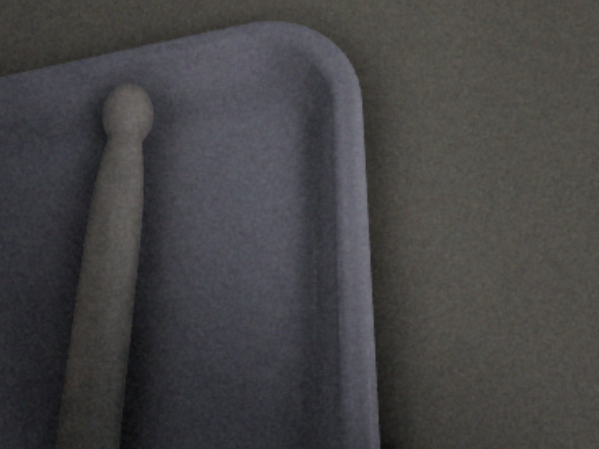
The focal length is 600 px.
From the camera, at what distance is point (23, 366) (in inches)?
6.68

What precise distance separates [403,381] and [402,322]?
0.01 meters

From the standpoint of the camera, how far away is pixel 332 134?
6.04 inches

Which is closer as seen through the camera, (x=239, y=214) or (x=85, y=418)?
(x=85, y=418)

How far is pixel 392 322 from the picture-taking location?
14.4 cm

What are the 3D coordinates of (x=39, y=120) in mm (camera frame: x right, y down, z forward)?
(-85, -35, 199)

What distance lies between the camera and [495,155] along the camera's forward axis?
151 mm

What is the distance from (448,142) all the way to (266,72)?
57 millimetres

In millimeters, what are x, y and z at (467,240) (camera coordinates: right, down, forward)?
(41, 4, 145)

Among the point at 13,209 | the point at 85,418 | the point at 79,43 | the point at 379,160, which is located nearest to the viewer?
the point at 85,418

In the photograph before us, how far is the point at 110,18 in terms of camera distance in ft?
0.70

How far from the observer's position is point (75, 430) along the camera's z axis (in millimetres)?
140

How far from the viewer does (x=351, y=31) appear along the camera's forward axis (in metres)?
0.18

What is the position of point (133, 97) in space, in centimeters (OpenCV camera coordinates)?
(-4.7, -3.6, 17.1)

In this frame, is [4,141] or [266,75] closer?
[266,75]

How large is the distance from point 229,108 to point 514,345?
10.3cm

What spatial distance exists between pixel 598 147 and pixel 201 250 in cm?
10.5

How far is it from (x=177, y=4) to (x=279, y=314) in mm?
119

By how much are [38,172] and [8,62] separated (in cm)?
5.6

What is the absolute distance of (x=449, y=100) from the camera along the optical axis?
160mm

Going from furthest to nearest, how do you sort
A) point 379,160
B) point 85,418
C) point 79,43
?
point 79,43 → point 379,160 → point 85,418

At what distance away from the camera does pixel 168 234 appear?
170 millimetres

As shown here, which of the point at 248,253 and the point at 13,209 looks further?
the point at 13,209
